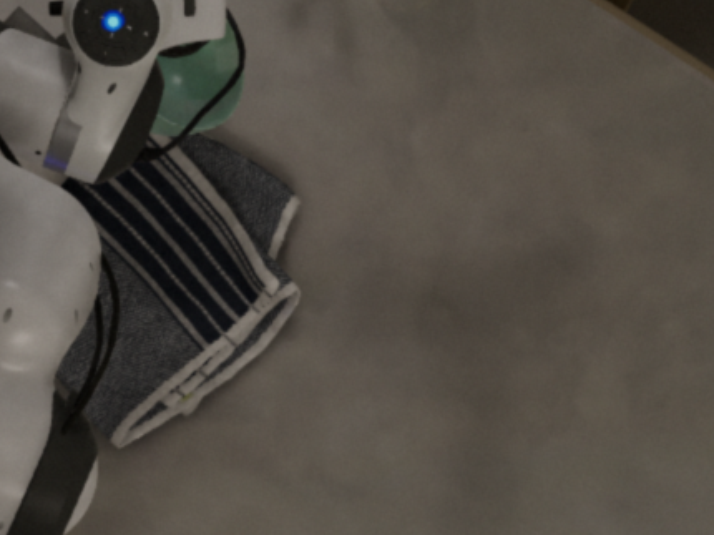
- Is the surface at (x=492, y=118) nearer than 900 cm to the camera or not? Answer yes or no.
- Yes
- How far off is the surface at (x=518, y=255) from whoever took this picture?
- Approximately 457 cm
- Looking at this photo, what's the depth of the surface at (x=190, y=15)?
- Approximately 414 cm
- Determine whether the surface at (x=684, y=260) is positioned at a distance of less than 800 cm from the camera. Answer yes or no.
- Yes
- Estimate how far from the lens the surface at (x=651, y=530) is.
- Approximately 451 cm
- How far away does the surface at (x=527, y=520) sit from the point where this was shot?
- Approximately 450 cm
